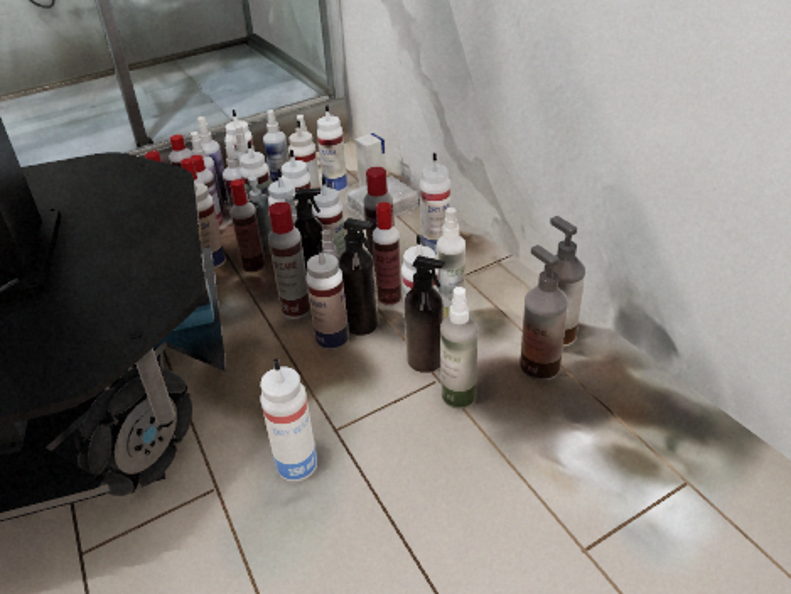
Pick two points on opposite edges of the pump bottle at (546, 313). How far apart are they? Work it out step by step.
Real size ≈ 5.1 cm
Edge pixels: (524, 311), (566, 315)
Apparent size = √((566 − 524)² + (315 − 311)²) = 42 px
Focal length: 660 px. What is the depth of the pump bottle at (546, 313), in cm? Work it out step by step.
Depth = focal length × real size ÷ apparent size = 660 × 5.1 ÷ 42 = 80.1 cm
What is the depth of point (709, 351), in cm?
81.7
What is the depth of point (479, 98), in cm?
106.8
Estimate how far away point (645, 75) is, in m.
0.768
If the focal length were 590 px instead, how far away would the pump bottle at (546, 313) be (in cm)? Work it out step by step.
Depth = focal length × real size ÷ apparent size = 590 × 5.1 ÷ 42 = 71.6 cm
